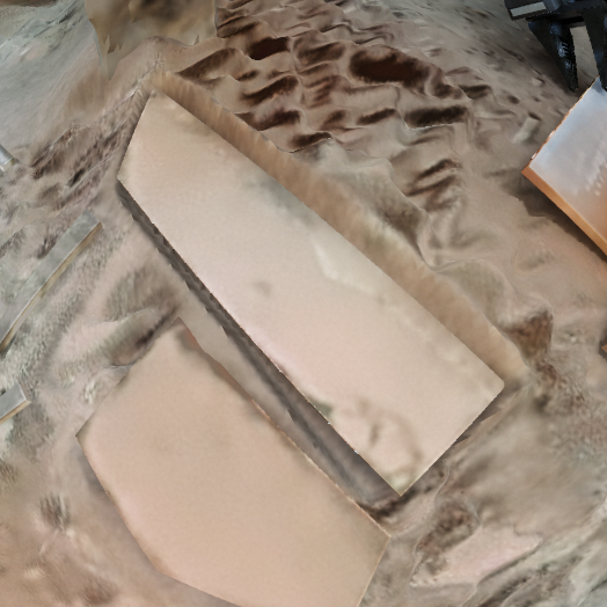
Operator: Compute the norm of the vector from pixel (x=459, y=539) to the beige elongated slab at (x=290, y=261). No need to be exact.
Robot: Around 21 cm
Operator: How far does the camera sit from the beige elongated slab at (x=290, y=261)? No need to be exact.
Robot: Around 26 cm
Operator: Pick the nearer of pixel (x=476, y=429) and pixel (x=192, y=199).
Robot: Pixel (x=476, y=429)
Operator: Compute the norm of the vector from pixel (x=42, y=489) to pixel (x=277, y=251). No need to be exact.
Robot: Around 24 cm
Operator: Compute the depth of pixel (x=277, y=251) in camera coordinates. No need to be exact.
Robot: Around 26 cm
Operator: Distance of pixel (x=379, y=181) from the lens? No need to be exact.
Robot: Around 24 cm
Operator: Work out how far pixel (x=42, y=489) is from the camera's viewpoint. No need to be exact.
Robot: Around 25 cm
